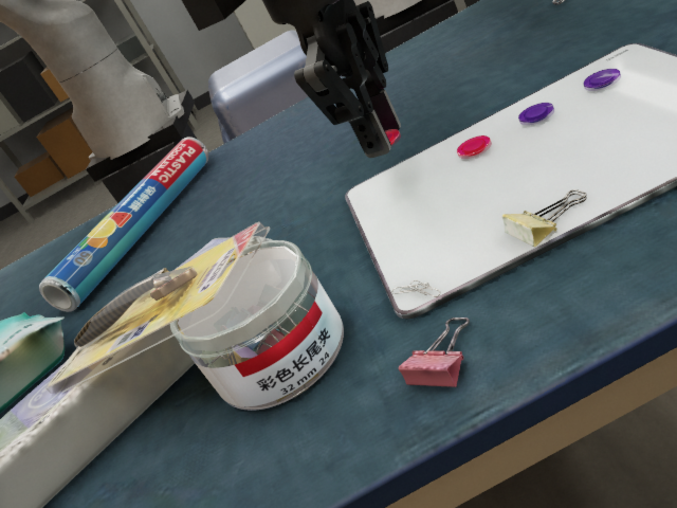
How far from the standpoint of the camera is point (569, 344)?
1.199ft

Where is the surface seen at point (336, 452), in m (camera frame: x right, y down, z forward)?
(-0.001, 0.112, 0.380)

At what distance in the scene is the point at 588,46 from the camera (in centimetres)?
66.6

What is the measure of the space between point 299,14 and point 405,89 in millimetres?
343

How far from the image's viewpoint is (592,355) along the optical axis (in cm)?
35.2

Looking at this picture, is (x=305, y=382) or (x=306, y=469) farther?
(x=305, y=382)

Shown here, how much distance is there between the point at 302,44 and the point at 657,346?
311 millimetres

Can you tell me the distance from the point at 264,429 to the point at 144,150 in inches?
31.58

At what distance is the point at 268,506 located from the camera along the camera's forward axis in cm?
37.1

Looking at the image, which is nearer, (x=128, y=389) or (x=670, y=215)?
(x=670, y=215)

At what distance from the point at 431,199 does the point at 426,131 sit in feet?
0.494

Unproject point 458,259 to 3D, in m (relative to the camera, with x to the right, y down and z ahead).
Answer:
(0.083, 0.004, 0.465)

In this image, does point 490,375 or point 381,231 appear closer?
point 490,375

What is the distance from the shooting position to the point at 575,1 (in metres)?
0.782

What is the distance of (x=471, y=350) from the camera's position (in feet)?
1.300

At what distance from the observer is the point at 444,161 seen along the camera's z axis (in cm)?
59.4

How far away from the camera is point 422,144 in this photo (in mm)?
659
